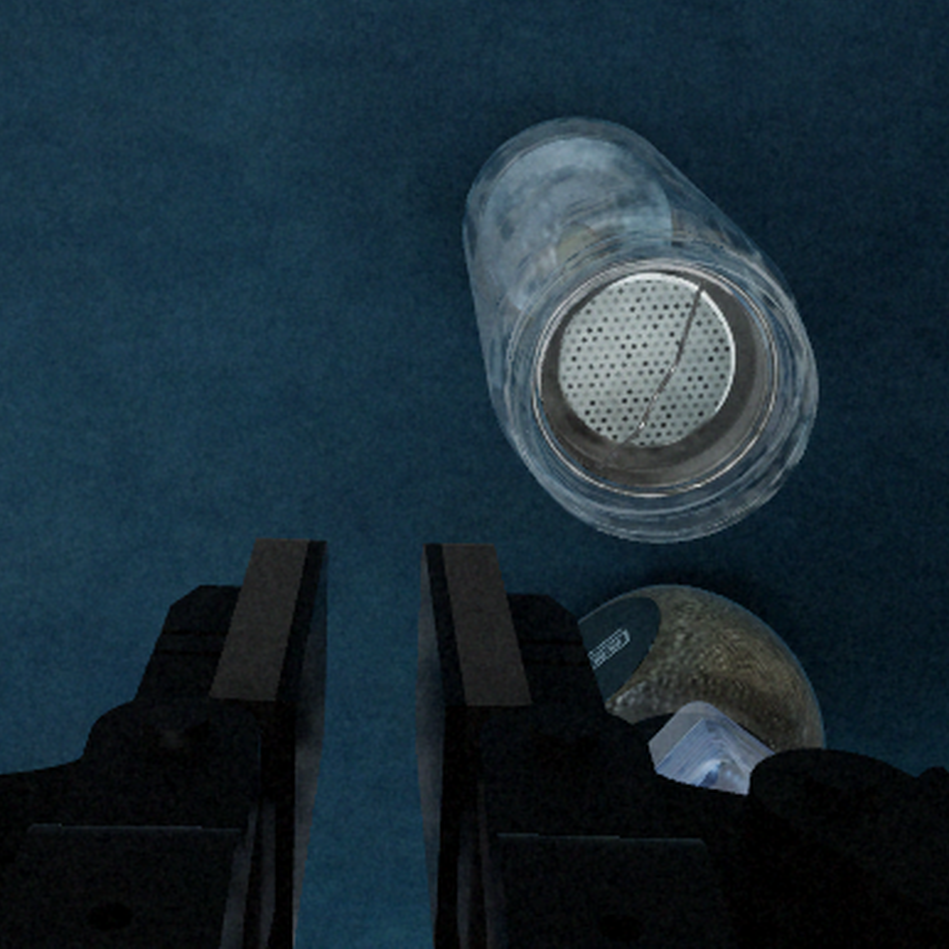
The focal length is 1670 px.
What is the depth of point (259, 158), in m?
0.498
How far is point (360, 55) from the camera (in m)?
0.489
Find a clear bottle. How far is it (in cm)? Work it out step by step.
Location: (542, 254)
Opposite edges: (511, 444), (732, 223)
Size in the image = sqrt((732 - 511)**2 + (444 - 223)**2) = 313 px
Real size ~ 6.4 cm
Depth = focal length * real size / size in the image = 1670 * 6.4 / 313 = 34.1 cm
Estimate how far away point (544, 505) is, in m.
0.530
